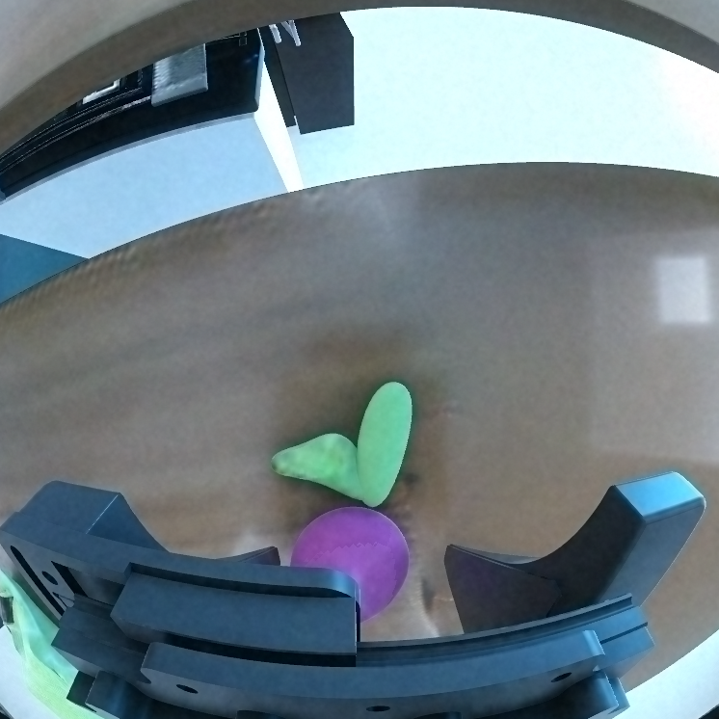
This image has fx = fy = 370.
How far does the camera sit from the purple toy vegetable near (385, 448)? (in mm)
Approximately 139mm.
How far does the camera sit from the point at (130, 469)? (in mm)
Approximately 158mm.
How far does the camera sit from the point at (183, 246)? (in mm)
Approximately 152mm.
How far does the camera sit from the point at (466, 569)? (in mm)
Approximately 117mm.
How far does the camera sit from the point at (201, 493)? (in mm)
Approximately 159mm.
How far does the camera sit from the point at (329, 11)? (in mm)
Approximately 61mm.
